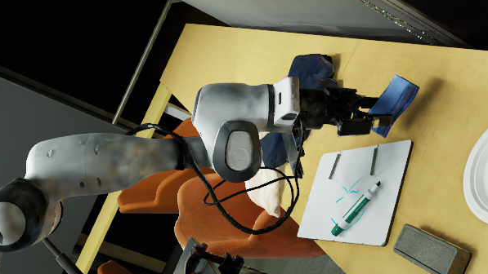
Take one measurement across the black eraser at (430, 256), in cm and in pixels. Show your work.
Actual size ~ 5.1 cm
Endpoints: (424, 269), (439, 238)
Size in pixels = sqrt((439 - 424)**2 + (269 - 238)**2) = 34 px
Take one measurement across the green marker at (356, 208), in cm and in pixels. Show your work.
Actual size ~ 11.8 cm
Endpoints: (340, 227), (380, 182)
Size in pixels = sqrt((380 - 340)**2 + (227 - 182)**2) = 60 px
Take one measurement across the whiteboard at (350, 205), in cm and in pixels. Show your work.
Actual size ~ 20.2 cm
Endpoints: (341, 242), (366, 146)
Size in pixels = sqrt((366 - 341)**2 + (242 - 146)**2) = 99 px
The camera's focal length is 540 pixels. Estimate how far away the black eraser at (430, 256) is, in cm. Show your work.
Depth = focal length * actual size / size in pixels = 540 * 5.1 / 34 = 81.0 cm
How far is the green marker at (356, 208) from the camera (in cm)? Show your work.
Depth = focal length * actual size / size in pixels = 540 * 11.8 / 60 = 106.2 cm
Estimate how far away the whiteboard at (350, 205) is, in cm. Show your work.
Depth = focal length * actual size / size in pixels = 540 * 20.2 / 99 = 110.2 cm
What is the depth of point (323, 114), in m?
0.946
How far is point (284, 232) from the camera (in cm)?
158.3
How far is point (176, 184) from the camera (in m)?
2.818
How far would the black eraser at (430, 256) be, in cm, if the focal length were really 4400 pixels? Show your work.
Depth = focal length * actual size / size in pixels = 4400 * 5.1 / 34 = 660.0 cm
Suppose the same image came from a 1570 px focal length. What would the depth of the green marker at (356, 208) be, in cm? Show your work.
Depth = focal length * actual size / size in pixels = 1570 * 11.8 / 60 = 308.8 cm
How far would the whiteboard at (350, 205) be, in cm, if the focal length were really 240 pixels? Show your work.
Depth = focal length * actual size / size in pixels = 240 * 20.2 / 99 = 49.0 cm
